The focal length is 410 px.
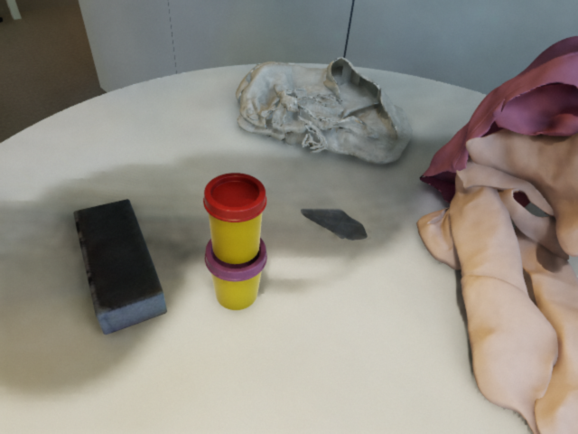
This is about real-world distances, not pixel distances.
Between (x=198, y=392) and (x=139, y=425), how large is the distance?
42mm

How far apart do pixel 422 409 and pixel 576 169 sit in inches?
9.00

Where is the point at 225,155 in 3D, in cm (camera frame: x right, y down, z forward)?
(-7.9, -7.6, 50.6)

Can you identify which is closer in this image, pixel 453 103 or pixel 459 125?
pixel 459 125

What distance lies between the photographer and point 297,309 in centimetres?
34.8

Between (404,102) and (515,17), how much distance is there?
39.1 cm

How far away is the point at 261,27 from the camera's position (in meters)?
1.387

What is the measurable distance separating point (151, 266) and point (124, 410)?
0.108m

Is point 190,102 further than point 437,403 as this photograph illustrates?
Yes

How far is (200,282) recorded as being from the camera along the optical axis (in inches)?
14.22

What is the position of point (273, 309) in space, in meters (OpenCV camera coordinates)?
(-0.013, 0.079, 0.346)

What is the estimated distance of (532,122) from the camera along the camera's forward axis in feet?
1.195

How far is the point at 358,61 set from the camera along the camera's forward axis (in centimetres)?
115.4

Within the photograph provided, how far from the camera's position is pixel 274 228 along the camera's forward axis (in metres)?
0.419

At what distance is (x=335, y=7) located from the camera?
3.712 ft

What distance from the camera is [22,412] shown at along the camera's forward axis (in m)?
0.272

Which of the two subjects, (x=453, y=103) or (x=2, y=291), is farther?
(x=453, y=103)
